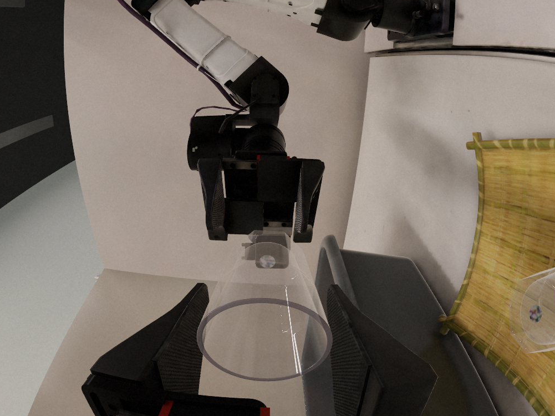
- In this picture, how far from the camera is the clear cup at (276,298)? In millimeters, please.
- 113 millimeters
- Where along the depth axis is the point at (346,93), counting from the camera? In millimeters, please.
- 693 millimeters
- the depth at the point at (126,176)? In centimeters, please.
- 78.2 centimeters
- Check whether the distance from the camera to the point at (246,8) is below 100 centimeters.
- yes
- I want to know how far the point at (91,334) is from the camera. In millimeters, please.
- 682 millimeters
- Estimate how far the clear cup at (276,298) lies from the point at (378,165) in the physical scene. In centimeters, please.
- 54.1 centimeters
